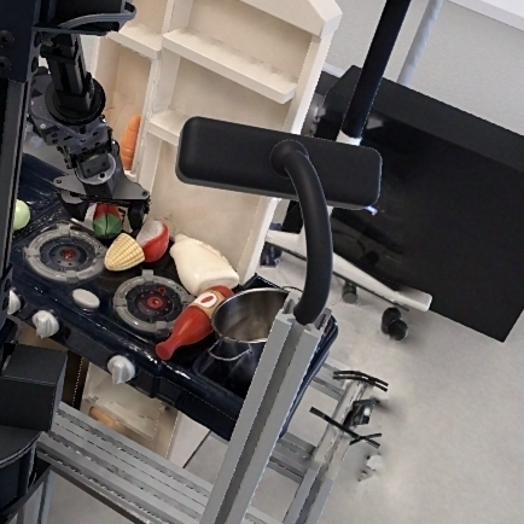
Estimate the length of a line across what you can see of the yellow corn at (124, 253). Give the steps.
Physical size ~ 4.1 cm
Edges: (108, 270), (137, 241)
Size in the image = sqrt((137 - 108)**2 + (270 - 241)**2) = 41 px
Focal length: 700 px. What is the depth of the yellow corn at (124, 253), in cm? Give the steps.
Distance from the camera = focal length * physical size / size in the image = 700 * 4.1 / 41 = 70.0 cm
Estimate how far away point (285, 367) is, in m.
0.308
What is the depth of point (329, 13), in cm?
63.0
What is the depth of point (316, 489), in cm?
91.5
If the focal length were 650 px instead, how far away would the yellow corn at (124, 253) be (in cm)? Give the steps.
Distance from the camera = focal length * physical size / size in the image = 650 * 4.1 / 41 = 65.0 cm
